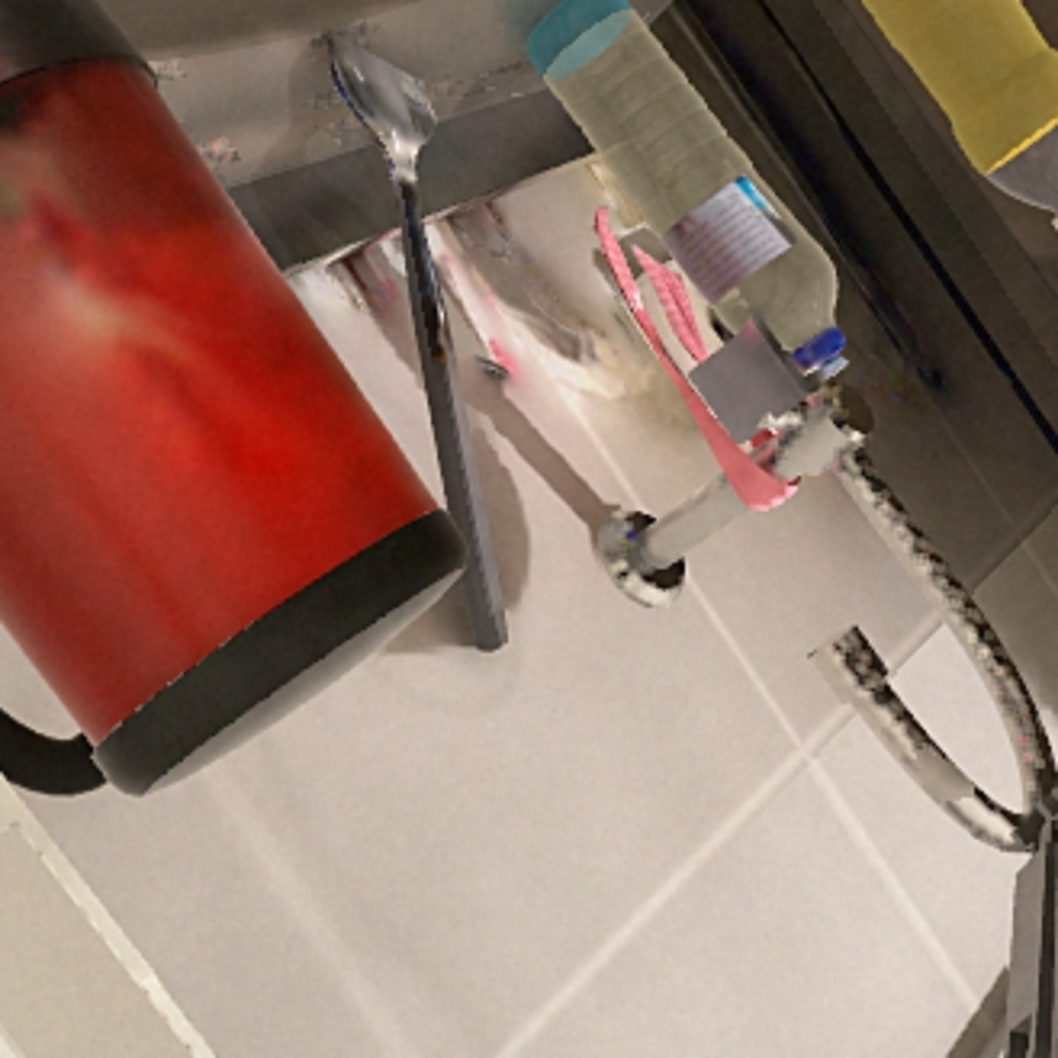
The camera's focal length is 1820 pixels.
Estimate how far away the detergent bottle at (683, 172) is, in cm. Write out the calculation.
Actual span ≈ 20.4 cm
Opposite edges: (553, 7), (813, 337)
Apparent span = √((813 − 553)² + (337 − 7)²) = 420 px
Depth = focal length × actual span / apparent span = 1820 × 20.4 / 420 = 88.4 cm
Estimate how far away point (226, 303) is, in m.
0.496
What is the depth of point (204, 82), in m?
0.689
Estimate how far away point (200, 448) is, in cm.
47.9
